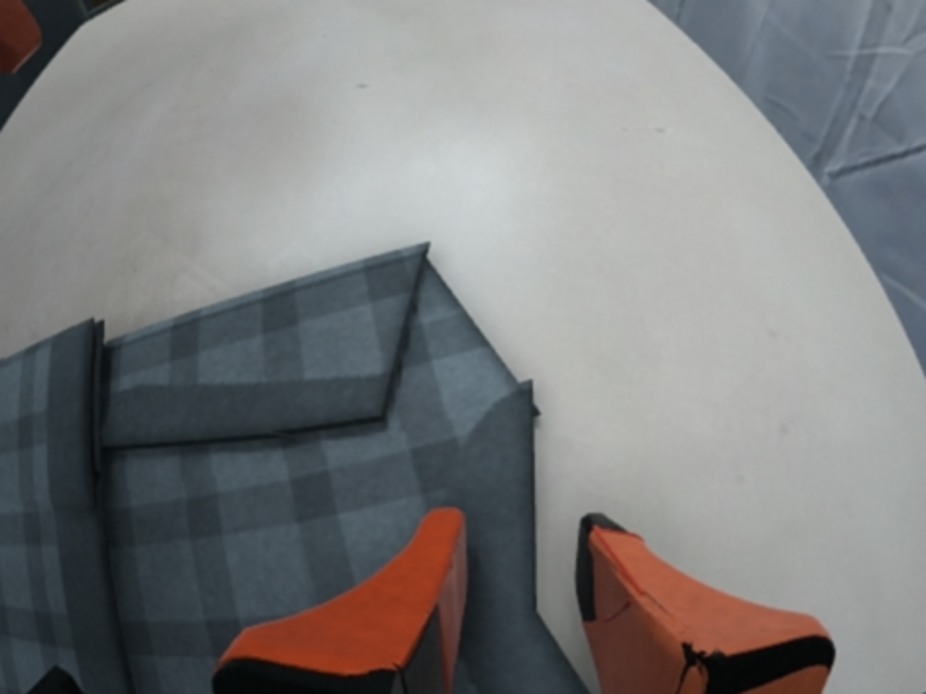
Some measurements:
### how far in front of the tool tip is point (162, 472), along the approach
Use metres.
0.013 metres

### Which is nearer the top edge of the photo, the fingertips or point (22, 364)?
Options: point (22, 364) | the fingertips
point (22, 364)

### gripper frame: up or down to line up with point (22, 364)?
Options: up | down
up

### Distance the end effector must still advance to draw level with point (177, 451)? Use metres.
0.018 metres

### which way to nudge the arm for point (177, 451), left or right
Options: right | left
left

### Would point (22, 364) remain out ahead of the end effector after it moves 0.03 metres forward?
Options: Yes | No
No

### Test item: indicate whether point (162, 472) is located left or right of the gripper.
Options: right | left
left

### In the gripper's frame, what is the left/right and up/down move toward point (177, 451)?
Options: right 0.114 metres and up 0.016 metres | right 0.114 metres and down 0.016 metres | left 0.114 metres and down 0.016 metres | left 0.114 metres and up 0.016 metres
left 0.114 metres and up 0.016 metres

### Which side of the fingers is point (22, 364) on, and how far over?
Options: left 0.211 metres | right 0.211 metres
left 0.211 metres

